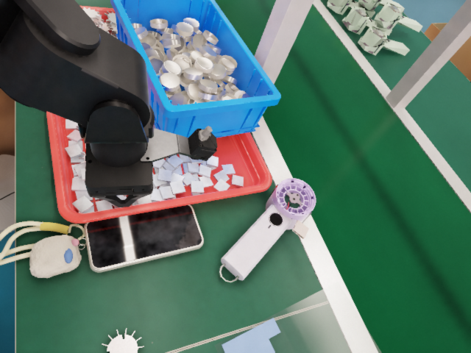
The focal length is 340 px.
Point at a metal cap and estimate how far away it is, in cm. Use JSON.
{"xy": [205, 64], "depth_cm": 56.8}
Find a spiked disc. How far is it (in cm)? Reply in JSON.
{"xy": [130, 348], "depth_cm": 38.9}
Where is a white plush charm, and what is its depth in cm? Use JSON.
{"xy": [51, 259], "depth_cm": 39.5}
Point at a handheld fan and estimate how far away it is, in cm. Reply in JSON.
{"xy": [258, 239], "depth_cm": 48.9}
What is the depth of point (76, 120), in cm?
28.5
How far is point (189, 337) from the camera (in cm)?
41.8
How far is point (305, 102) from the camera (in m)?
0.774
